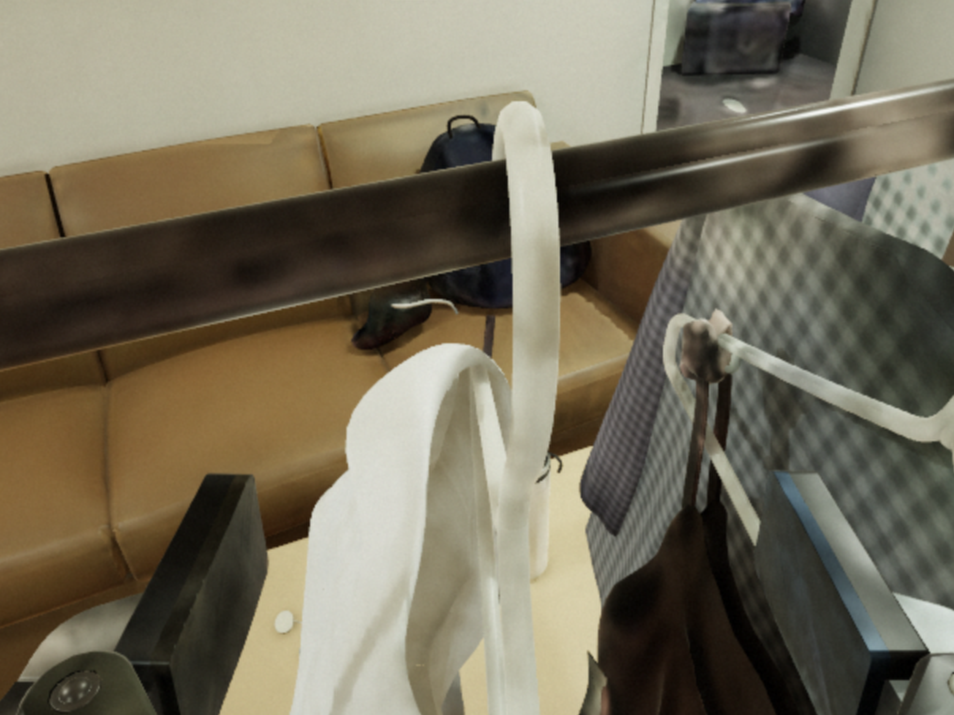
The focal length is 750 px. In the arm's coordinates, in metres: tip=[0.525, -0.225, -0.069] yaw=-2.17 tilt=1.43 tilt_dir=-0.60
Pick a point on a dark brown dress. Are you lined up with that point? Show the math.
Dark brown dress: at (665, 644)
Spot straight below the gripper: (510, 479)
Offset right in the image ≈ 0.089 m
Offset up in the image ≈ 0.148 m (measured in the arm's xy plane; from this camera angle, the point appears below the landing spot)
Image right, in the arm's axes = (cos(yaw), sin(yaw)) = (cos(-2.17), sin(-2.17)) = (-0.564, -0.826)
Image up, in the arm's axes = (-sin(yaw), cos(yaw)) = (0.826, -0.564)
Move = offset right * image right + offset up * image up = 0.089 * (-0.564, -0.826) + 0.148 * (0.826, -0.564) = (0.072, -0.157) m
Target = tip + move = (0.525, -0.225) + (0.072, -0.157) = (0.597, -0.382) m
Distance to move = sqrt(0.072^2 + (-0.157)^2) = 0.173 m
Lined up (within 0.02 m)? 0.173 >= 0.02, so no
